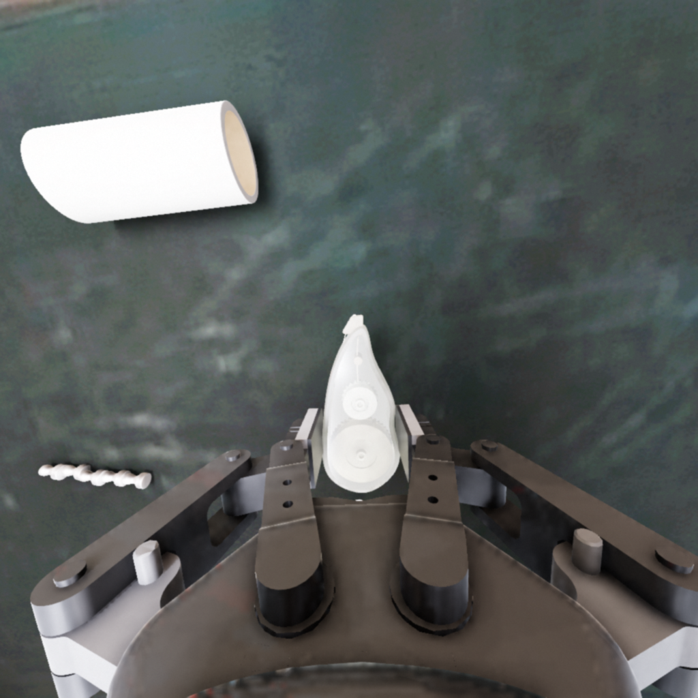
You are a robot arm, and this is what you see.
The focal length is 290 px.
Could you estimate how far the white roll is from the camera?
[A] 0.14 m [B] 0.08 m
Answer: A
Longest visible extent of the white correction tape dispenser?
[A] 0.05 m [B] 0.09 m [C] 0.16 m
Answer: B
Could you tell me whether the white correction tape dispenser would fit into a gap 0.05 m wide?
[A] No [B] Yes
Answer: B
